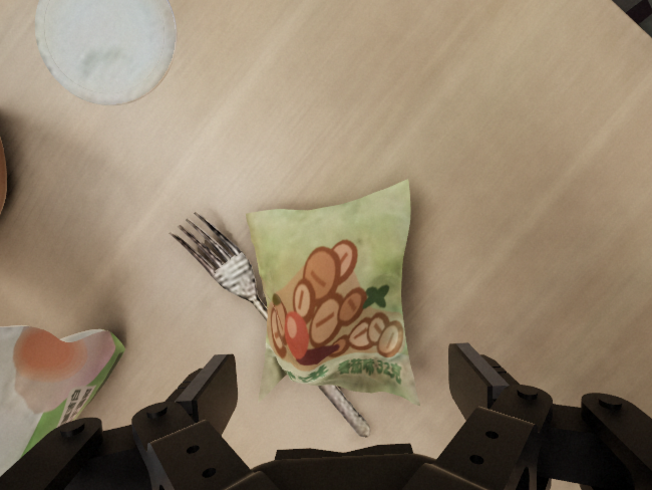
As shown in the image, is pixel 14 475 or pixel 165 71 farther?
pixel 165 71

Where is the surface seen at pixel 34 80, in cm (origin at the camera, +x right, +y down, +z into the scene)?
(-16.6, -9.4, 21.1)

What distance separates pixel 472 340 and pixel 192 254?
178mm

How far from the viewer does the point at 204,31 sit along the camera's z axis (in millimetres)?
205

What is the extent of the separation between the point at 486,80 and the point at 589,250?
0.391ft

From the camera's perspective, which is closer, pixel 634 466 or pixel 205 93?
pixel 634 466

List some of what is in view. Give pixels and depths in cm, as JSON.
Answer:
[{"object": "white round disc", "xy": [85, 42], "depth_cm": 20.6}, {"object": "small green snack bag", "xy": [353, 304], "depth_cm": 18.4}, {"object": "metal fork", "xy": [237, 279], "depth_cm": 21.5}]

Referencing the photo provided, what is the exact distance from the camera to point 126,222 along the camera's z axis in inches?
8.54

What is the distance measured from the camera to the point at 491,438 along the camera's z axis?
0.070m

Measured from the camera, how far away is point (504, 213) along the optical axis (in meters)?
0.208

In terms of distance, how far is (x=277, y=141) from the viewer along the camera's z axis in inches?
8.22

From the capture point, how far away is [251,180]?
212 mm

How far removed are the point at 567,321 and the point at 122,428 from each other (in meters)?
0.234

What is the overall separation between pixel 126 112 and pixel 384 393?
0.228 m

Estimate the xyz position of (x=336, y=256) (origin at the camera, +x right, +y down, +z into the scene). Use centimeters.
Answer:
(0.6, 0.6, 18.7)

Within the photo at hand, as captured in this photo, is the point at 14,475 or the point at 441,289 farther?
the point at 441,289

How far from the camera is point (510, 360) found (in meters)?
0.216

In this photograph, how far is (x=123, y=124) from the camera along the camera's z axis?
8.32 inches
